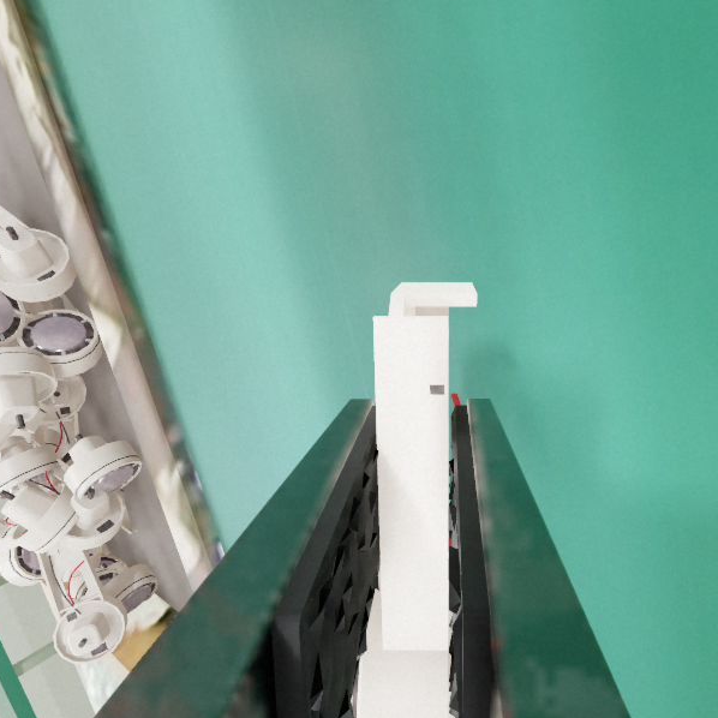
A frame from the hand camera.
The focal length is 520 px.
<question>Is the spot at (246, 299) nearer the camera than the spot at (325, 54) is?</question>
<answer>No</answer>
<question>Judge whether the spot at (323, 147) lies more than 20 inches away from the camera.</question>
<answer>No</answer>
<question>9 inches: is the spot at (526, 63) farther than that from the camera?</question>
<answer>No</answer>
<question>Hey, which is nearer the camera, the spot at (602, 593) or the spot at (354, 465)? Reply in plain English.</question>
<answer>Between the spot at (602, 593) and the spot at (354, 465), the one more in the foreground is the spot at (354, 465).</answer>
